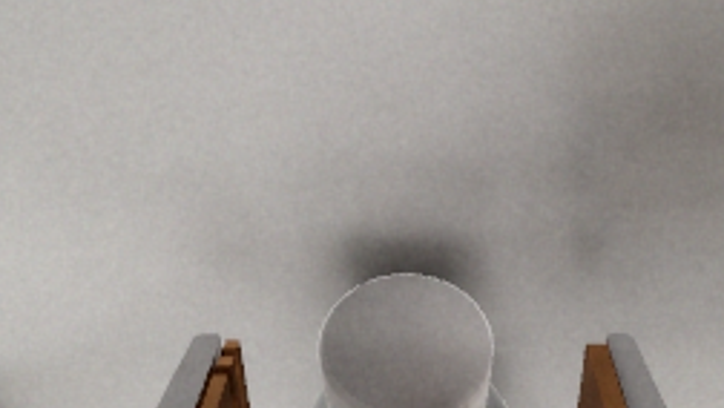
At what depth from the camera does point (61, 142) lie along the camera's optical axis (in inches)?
4.61

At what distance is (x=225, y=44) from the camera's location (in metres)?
0.103

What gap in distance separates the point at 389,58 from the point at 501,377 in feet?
0.275

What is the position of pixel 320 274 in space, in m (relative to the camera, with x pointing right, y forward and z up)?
(-0.007, 0.137, -0.012)

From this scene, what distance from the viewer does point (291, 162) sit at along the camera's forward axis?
0.117 metres

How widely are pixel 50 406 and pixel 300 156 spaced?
10.0 centimetres

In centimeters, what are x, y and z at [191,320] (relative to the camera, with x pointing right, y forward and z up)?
(-3.2, 15.0, -2.2)

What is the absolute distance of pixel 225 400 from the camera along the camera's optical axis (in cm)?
10.7

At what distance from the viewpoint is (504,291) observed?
0.138 meters

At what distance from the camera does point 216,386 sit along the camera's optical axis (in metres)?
0.106

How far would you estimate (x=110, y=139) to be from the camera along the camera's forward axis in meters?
0.116

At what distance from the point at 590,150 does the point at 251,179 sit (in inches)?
1.97

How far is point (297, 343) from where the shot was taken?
6.07 inches

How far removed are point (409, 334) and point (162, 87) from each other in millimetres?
48

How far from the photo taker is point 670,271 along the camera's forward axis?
0.431 ft

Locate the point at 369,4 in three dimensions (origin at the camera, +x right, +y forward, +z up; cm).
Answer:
(0.1, 9.7, 2.4)
